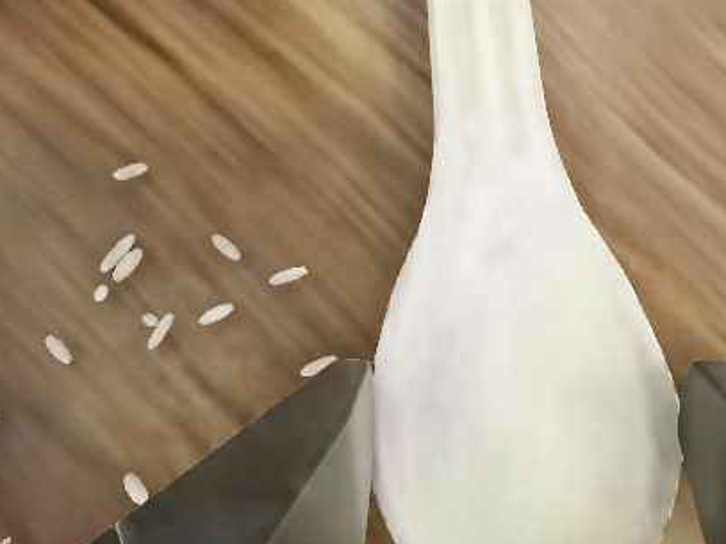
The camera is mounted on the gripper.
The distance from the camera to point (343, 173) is 0.12 meters.
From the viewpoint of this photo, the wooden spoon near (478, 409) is 0.08 meters away.
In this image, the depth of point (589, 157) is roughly 0.12 meters.
